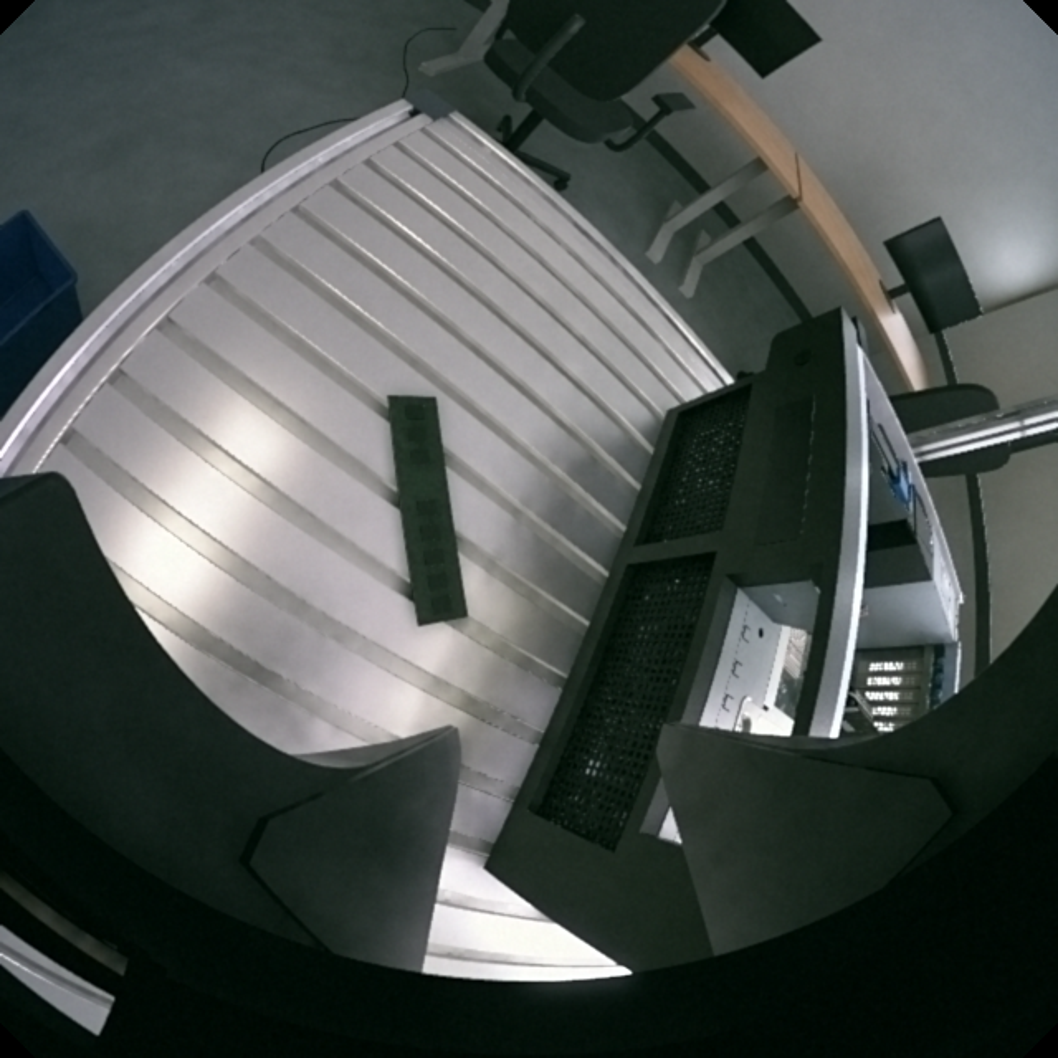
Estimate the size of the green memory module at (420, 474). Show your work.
True span ≈ 13.3 cm
Edges: (409, 395), (442, 621)
Apparent span = √((442 − 409)² + (621 − 395)²) = 228 px
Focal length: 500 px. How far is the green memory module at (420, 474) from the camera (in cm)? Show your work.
Distance = focal length × true span ÷ apparent span = 500 × 13.3 ÷ 228 = 29.2 cm
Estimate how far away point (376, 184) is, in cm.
29.2
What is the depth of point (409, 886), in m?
0.07
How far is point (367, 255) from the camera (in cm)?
28.3
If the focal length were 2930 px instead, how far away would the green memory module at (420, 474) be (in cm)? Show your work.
Distance = focal length × true span ÷ apparent span = 2930 × 13.3 ÷ 228 = 170.9 cm
